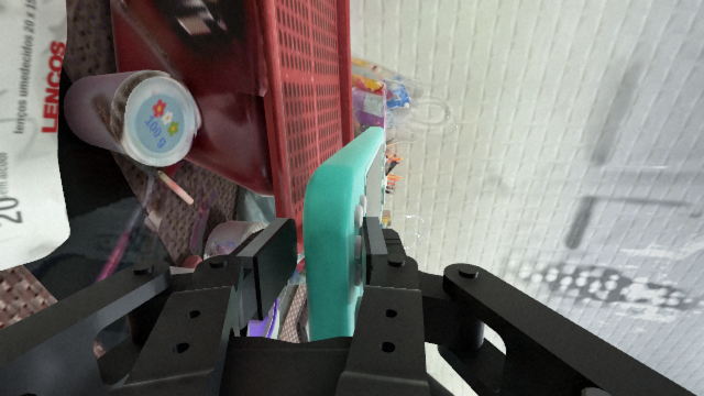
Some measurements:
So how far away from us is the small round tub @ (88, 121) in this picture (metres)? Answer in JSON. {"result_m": 0.200}
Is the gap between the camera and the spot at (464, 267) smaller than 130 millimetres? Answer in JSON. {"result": true}
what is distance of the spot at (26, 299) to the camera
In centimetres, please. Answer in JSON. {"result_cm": 19.5}
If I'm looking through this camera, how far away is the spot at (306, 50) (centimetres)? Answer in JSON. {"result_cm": 30.3}
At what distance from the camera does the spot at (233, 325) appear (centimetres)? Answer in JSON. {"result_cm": 7.1}
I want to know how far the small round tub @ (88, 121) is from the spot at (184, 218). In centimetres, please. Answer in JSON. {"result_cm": 14.2}
